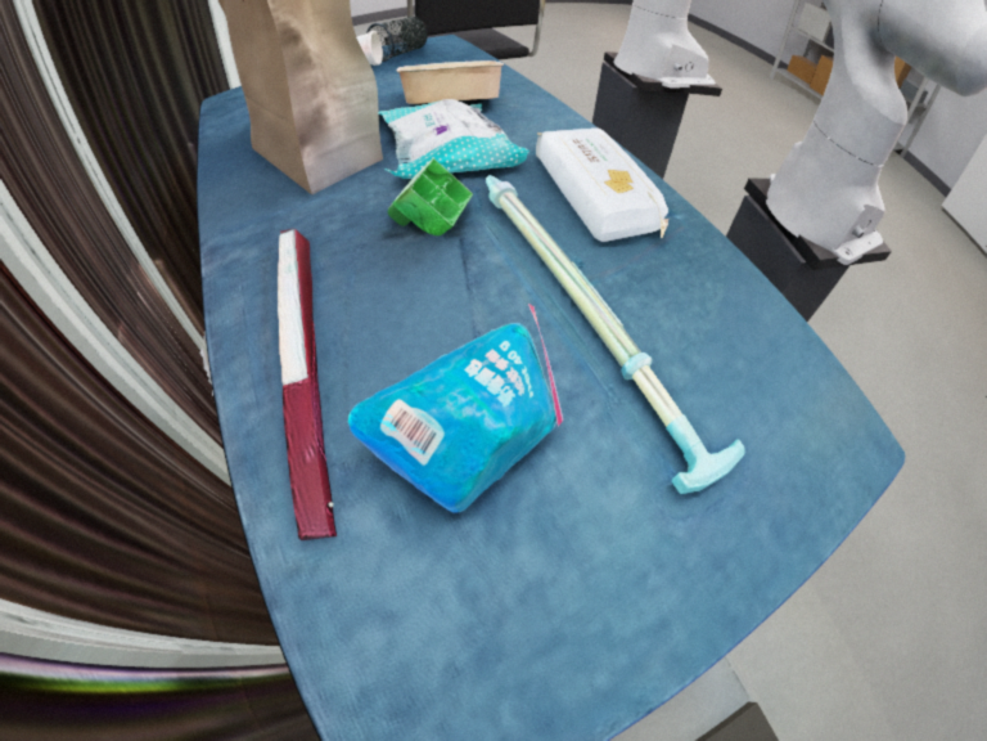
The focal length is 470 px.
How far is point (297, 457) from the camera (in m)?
0.34
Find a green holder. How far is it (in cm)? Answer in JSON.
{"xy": [441, 206], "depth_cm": 49.6}
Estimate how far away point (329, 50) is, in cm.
42.1
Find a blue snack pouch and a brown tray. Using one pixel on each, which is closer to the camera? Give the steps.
Blue snack pouch: pixel (456, 453), depth ≈ 28.9 cm
Brown tray: pixel (435, 76), depth ≈ 59.4 cm
Compare the depths: 28.9 < 59.4
Closer to the camera: blue snack pouch
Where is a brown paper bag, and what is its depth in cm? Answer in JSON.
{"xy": [280, 41], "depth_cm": 36.6}
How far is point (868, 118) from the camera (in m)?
0.36
